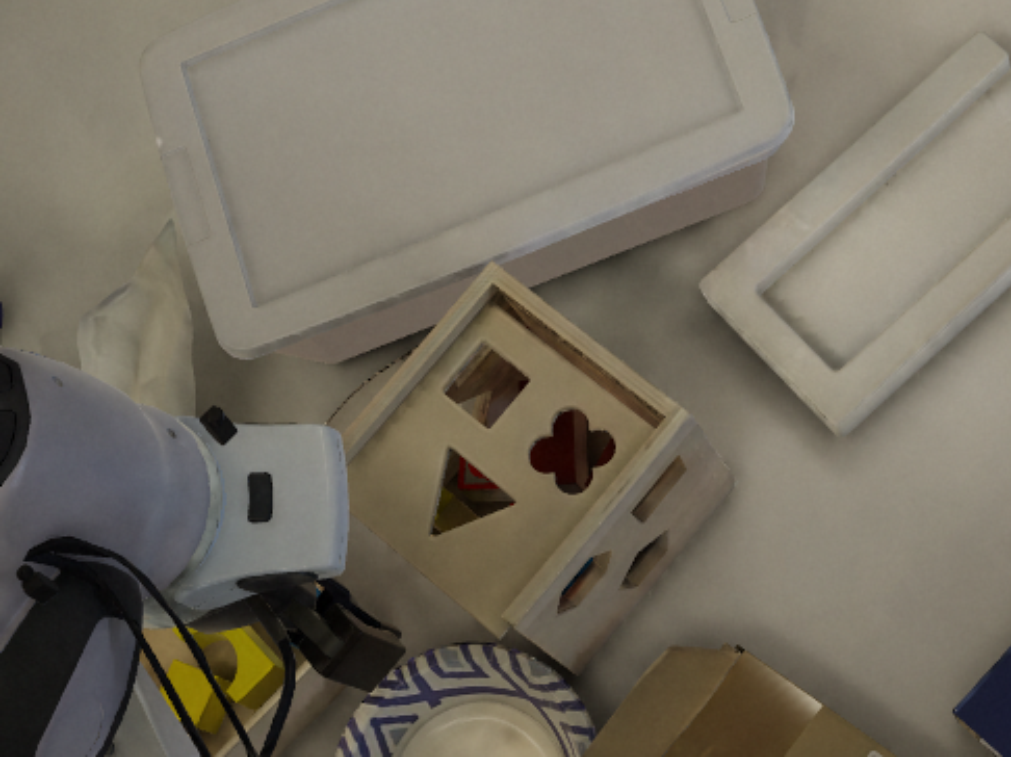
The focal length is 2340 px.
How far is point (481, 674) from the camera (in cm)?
127.5
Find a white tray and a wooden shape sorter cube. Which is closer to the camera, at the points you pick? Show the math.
White tray: pixel (820, 285), depth ≈ 131.9 cm
Wooden shape sorter cube: pixel (552, 539), depth ≈ 118.1 cm
Compare the depths: 118.1 < 131.9
Closer: wooden shape sorter cube
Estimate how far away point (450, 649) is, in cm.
127.1
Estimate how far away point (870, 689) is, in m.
1.257
